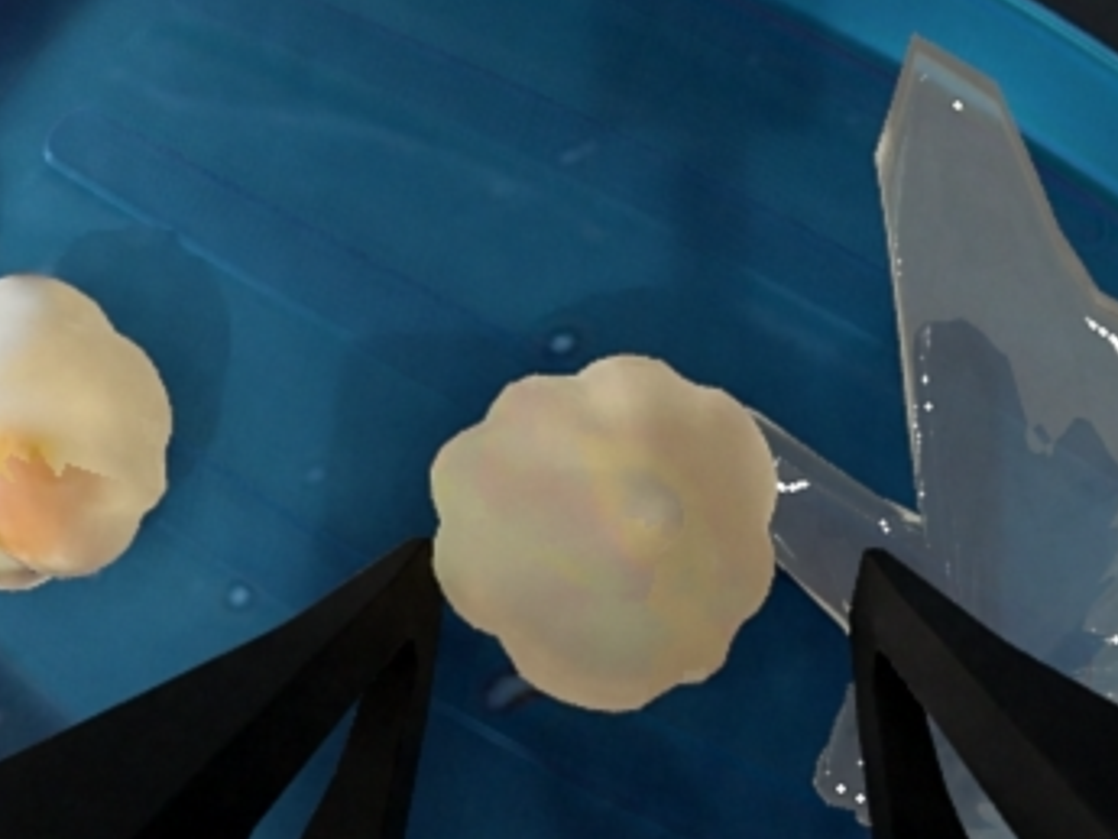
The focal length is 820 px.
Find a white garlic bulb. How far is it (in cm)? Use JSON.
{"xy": [640, 506], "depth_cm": 8.3}
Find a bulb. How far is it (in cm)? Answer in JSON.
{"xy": [34, 367], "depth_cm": 8.9}
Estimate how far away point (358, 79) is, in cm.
14.2
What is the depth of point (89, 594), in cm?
11.4
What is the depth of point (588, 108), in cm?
14.4
